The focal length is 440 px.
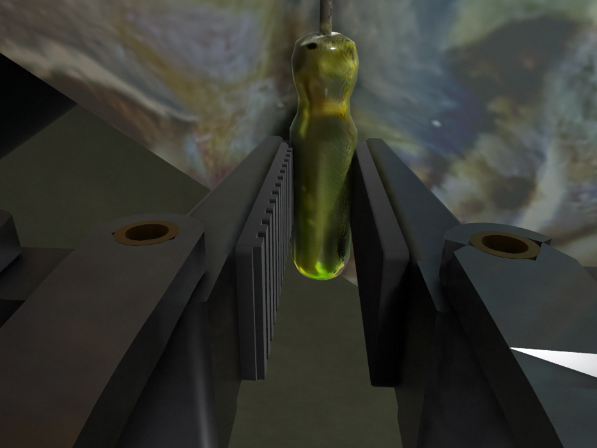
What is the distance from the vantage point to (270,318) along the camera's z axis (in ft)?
0.218

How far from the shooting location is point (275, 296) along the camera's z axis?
0.071 metres

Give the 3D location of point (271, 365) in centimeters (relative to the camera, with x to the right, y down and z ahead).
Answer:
(-8.8, 47.1, 147.5)

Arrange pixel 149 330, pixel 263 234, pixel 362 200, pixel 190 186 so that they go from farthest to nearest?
pixel 190 186 > pixel 362 200 > pixel 263 234 > pixel 149 330

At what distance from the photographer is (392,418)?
5.024 ft

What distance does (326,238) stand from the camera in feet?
0.367

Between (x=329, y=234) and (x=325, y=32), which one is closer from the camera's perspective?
(x=325, y=32)

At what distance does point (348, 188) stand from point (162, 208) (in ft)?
3.574

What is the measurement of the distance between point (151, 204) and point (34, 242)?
0.456 meters

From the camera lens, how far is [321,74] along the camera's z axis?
88 millimetres

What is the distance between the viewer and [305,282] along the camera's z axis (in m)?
1.197

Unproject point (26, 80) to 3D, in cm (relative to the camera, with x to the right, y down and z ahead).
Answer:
(-18.7, -9.9, 30.7)

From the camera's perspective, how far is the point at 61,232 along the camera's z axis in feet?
4.159

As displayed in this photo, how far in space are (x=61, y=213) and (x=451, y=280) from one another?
135.3cm

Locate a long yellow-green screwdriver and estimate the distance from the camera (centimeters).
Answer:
(328, 257), 11.6 centimeters

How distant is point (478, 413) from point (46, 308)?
0.123 feet

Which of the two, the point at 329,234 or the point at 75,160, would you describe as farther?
the point at 75,160

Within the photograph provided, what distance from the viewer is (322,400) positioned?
5.070 ft
